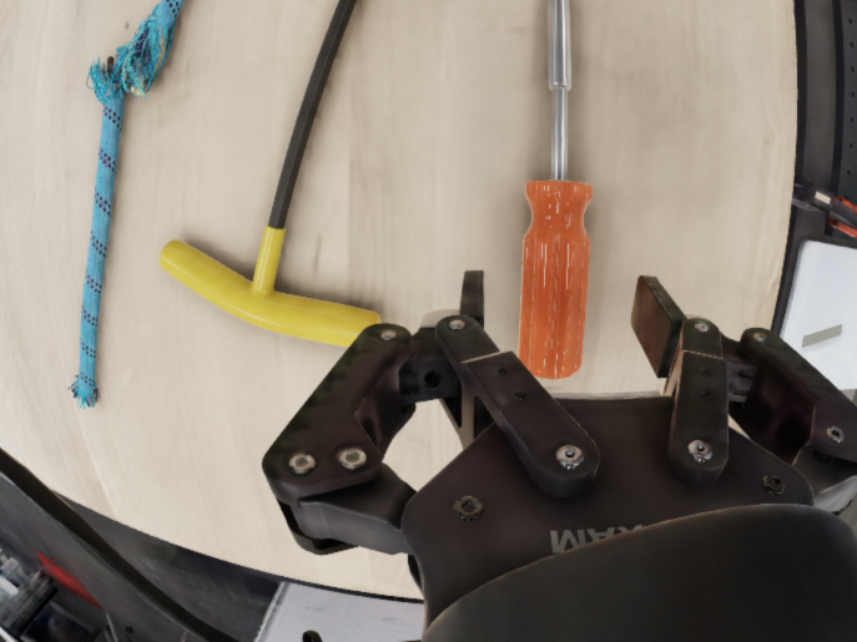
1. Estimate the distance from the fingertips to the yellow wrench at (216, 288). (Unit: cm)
16.6
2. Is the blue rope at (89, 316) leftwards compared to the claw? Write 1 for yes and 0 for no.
1
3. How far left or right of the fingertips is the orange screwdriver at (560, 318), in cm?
0.4 right
